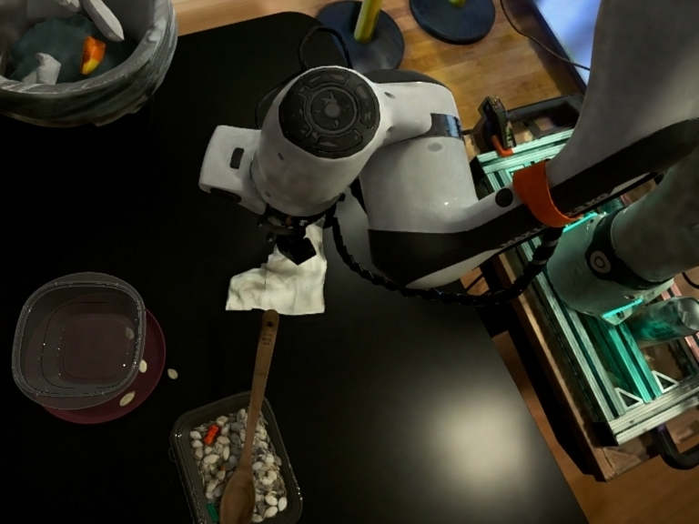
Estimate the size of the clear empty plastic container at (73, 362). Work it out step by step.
True size ≈ 18.1 cm
Opposite edges: (78, 272), (78, 409)
Size in the image = 409 - 272 = 137 px
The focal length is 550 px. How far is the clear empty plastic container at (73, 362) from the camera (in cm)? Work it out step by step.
Distance from the camera = focal length * true size / size in the image = 550 * 18.1 / 137 = 72.7 cm
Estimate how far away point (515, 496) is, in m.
0.851
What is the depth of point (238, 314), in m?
0.858
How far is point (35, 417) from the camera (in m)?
0.758
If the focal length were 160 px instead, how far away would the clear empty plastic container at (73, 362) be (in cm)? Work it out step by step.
Distance from the camera = focal length * true size / size in the image = 160 * 18.1 / 137 = 21.1 cm
